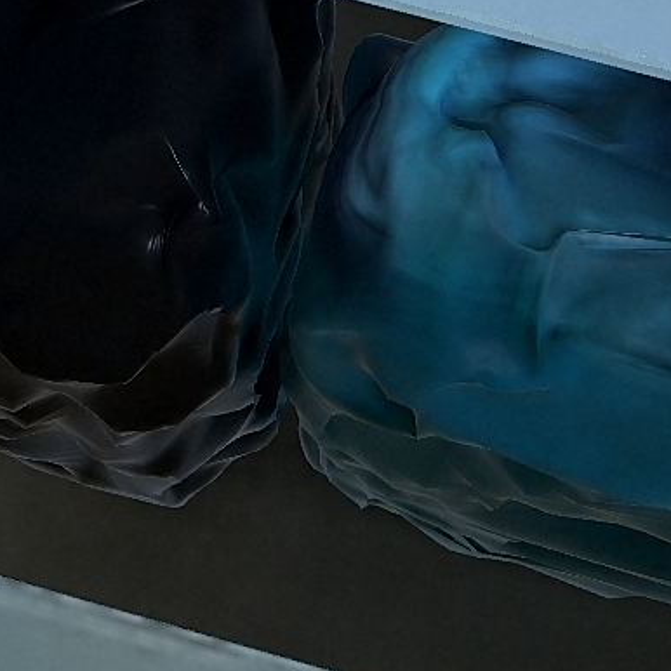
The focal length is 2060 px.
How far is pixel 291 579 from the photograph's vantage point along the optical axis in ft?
4.399

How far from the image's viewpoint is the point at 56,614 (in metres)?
0.632

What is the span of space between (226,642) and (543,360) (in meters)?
0.170

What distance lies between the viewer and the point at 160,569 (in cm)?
134.2

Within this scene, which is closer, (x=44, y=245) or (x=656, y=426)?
(x=656, y=426)

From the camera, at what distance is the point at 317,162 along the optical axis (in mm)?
1064

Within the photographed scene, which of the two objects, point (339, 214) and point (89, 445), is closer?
point (339, 214)

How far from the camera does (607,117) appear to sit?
72.8 centimetres

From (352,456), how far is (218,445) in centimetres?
14.1

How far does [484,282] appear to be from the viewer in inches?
28.71

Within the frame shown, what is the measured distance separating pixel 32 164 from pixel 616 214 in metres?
0.234

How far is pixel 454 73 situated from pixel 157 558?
66.1 centimetres

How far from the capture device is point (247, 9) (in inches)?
31.88

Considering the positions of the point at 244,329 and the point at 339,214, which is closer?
the point at 339,214

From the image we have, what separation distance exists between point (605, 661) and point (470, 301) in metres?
0.648

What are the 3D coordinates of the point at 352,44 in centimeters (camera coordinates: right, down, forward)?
(1.1, -19.9, 140.5)

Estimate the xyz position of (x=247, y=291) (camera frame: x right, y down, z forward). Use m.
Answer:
(-0.036, -0.018, 0.852)

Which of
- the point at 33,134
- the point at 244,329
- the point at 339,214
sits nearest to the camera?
the point at 339,214

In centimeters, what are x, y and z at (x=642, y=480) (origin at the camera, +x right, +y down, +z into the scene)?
(11.7, 5.5, 79.1)

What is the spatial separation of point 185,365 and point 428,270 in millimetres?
195

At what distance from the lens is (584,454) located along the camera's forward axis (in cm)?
78.2

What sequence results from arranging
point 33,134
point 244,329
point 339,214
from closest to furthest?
1. point 339,214
2. point 33,134
3. point 244,329

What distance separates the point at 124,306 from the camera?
31.85 inches
